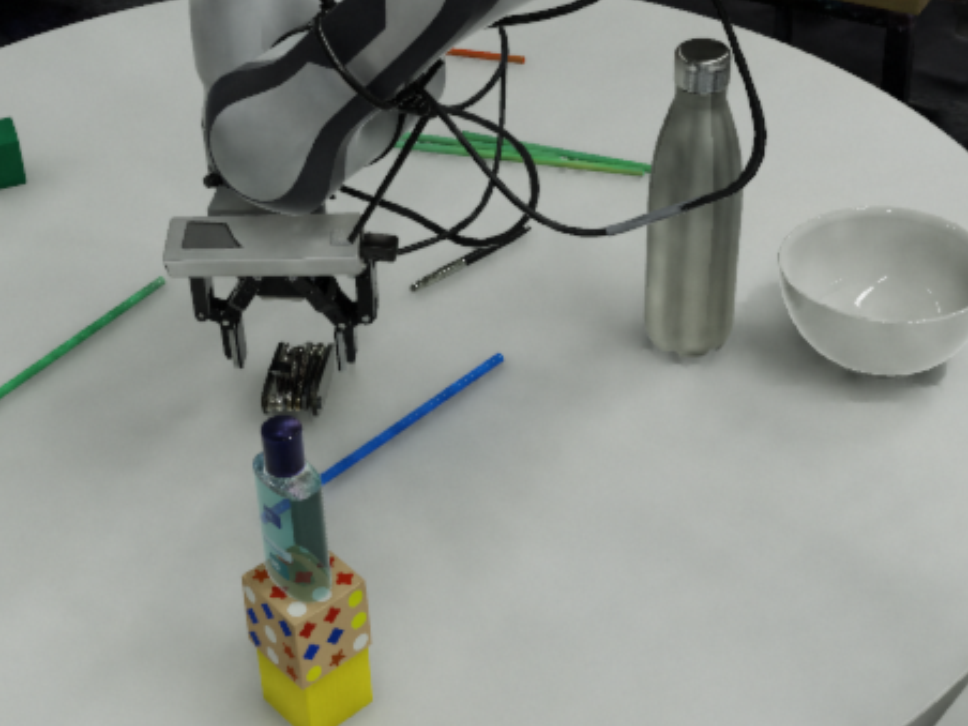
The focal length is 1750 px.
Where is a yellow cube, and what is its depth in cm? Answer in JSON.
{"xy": [294, 703], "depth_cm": 105.4}
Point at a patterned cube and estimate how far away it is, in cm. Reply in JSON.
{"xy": [303, 639], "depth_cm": 101.1}
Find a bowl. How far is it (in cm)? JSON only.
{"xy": [917, 313], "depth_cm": 134.3}
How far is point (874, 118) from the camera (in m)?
1.622
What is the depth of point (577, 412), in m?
1.301
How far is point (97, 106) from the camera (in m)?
1.780
